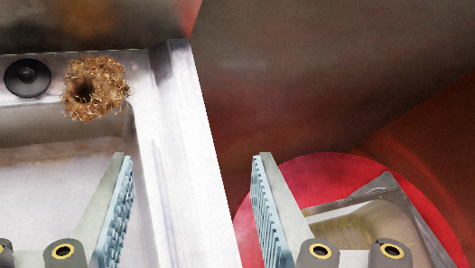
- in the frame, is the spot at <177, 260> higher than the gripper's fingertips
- no
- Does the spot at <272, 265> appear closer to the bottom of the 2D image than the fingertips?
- yes
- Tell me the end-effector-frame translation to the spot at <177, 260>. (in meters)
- left: 0.015 m; down: 0.180 m; forward: 0.136 m
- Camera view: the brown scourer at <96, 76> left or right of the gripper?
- left
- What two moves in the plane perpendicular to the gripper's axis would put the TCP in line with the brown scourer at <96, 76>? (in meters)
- left: 0.100 m; down: 0.031 m
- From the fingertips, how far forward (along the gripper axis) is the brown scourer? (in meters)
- about 0.241 m
